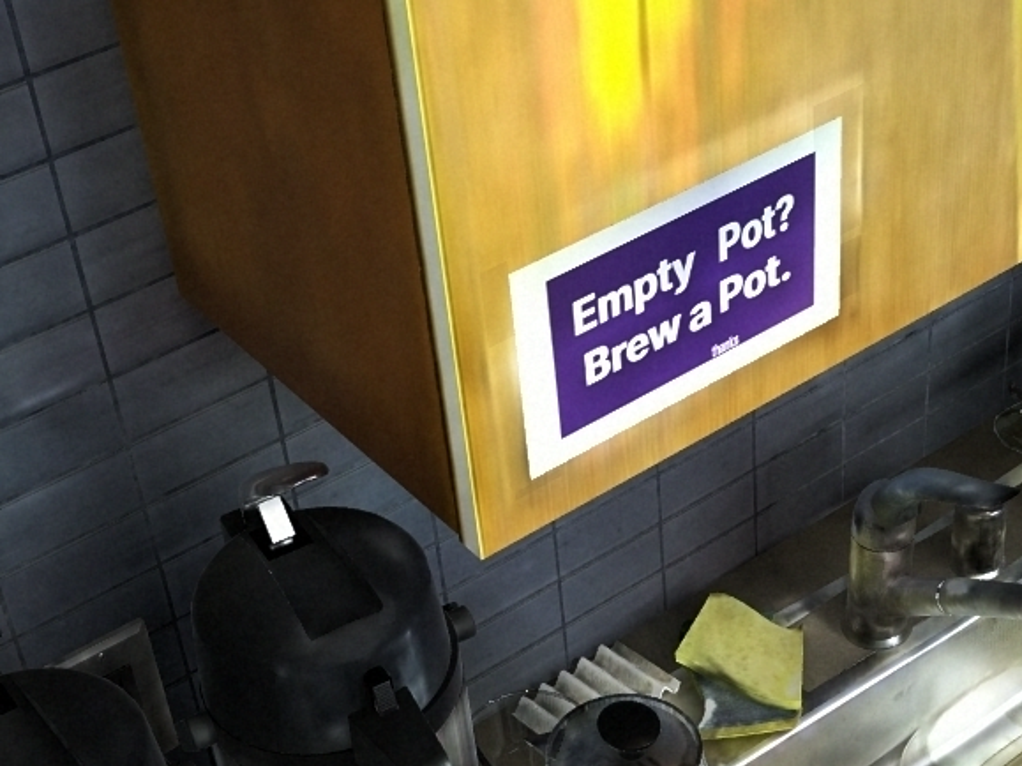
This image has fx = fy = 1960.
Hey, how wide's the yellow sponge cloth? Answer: around 0.09 m
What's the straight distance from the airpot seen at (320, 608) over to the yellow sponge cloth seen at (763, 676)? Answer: around 0.53 m
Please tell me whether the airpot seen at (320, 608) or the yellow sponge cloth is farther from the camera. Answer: the yellow sponge cloth
